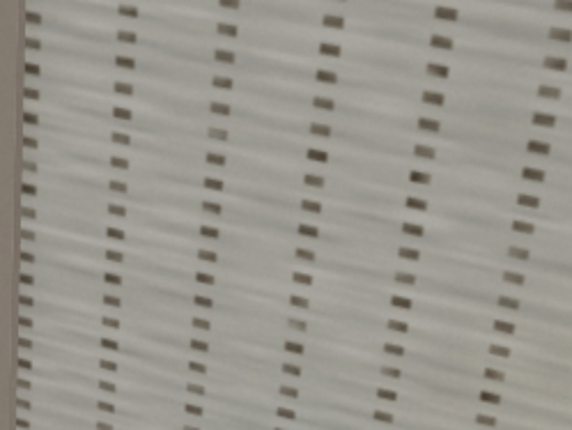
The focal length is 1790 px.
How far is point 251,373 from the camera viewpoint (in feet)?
3.676

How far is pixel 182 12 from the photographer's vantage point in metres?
1.027

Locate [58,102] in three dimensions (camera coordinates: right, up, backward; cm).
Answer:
(-13.8, 6.8, -108.1)

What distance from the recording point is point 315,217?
1.056 metres

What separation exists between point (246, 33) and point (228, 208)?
0.370 ft

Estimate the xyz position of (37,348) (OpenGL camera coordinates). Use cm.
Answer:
(-16.3, -8.8, -117.1)

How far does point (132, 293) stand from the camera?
1.125 m

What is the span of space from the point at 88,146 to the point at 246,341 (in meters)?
0.156

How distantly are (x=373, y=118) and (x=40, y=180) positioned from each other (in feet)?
0.739

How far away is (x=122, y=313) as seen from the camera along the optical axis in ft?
3.722

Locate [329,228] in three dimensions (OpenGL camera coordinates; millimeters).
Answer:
(25, -8, -1056)

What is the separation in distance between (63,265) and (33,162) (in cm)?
7.2

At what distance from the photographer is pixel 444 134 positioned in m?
1.005

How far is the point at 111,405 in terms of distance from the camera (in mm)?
1171

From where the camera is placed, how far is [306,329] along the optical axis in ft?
3.584

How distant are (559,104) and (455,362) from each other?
0.177 meters

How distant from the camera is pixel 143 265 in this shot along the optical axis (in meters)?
1.112
